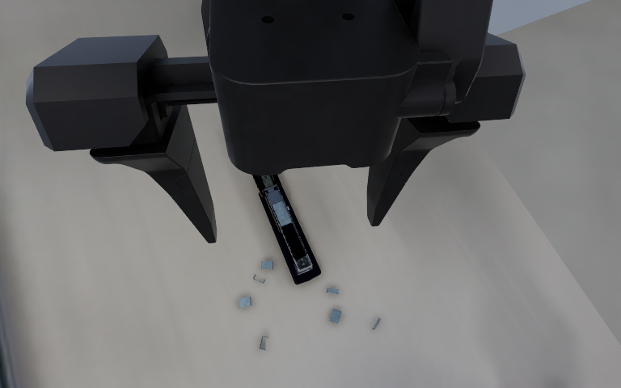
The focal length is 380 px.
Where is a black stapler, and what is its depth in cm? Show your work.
Pixel: (292, 237)
Endpoints: (273, 231), (297, 220)
Size in the image = √((297 - 273)² + (231 - 220)²) = 26 px
Actual size ≈ 3.0 cm
Depth = focal length · actual size / size in the image = 380 · 3.0 / 26 = 43.8 cm
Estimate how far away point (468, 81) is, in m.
0.099
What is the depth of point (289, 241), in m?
0.419
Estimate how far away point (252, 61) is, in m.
0.083
